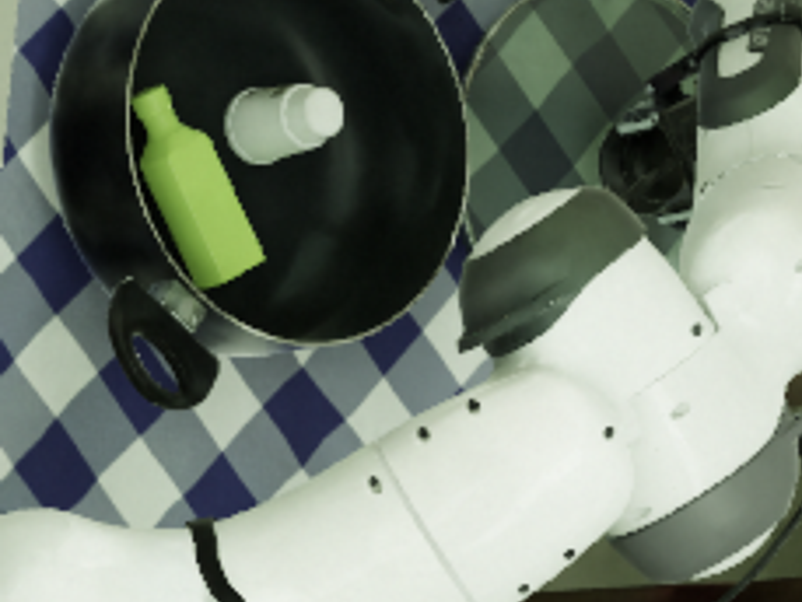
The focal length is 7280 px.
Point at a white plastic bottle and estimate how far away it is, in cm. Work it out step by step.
Location: (292, 113)
Opposite edges: (280, 88), (287, 157)
Apparent span = √((287 − 280)² + (157 − 88)²) = 69 px
Actual span ≈ 4.1 cm
Distance from the camera = focal length × actual span ÷ apparent span = 7280 × 4.1 ÷ 69 = 432.6 cm
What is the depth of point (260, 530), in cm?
368.4
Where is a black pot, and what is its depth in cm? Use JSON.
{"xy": [358, 29], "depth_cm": 429.3}
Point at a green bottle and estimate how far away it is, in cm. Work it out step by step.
Location: (211, 239)
Opposite edges: (145, 91), (232, 276)
Apparent span = √((232 − 145)² + (276 − 91)²) = 204 px
Actual span ≈ 11.8 cm
Distance from the camera = focal length × actual span ÷ apparent span = 7280 × 11.8 ÷ 204 = 421.1 cm
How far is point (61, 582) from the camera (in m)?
3.647
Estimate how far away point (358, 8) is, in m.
4.278
